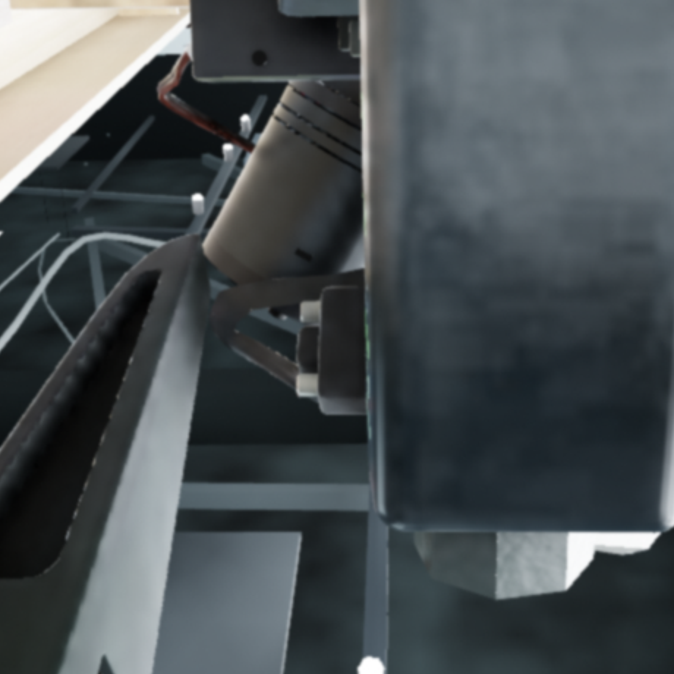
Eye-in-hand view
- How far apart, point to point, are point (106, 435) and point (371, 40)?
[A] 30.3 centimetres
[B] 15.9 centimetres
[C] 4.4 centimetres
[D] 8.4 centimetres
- [C]
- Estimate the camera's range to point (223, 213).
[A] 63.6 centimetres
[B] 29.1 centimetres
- [B]
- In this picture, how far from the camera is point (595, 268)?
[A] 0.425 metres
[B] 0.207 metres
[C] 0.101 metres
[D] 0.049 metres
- [C]
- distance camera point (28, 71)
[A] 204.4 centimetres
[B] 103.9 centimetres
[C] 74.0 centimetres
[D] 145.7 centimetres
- [D]
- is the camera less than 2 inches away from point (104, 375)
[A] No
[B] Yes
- [A]
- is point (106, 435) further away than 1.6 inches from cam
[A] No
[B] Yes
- [B]
